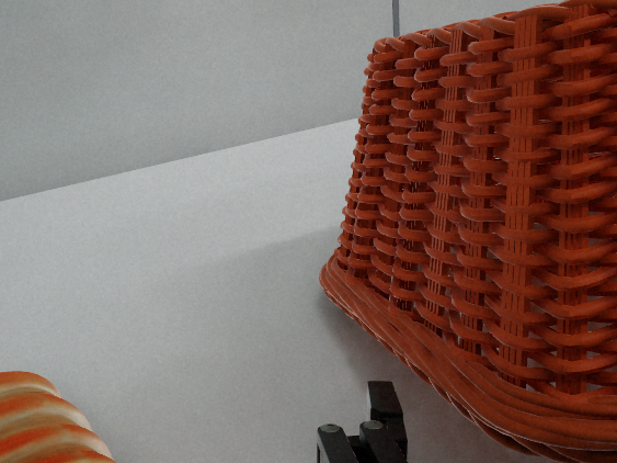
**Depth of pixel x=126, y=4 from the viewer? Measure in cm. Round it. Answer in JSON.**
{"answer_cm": 40}

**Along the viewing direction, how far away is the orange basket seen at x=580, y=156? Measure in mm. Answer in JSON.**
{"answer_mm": 169}

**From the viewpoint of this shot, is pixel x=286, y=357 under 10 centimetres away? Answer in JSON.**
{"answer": false}

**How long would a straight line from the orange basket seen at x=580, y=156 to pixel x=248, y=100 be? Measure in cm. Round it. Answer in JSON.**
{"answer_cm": 31}

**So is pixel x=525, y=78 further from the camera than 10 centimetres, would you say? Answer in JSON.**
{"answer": true}

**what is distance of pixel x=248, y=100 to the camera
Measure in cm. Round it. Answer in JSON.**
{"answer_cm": 46}

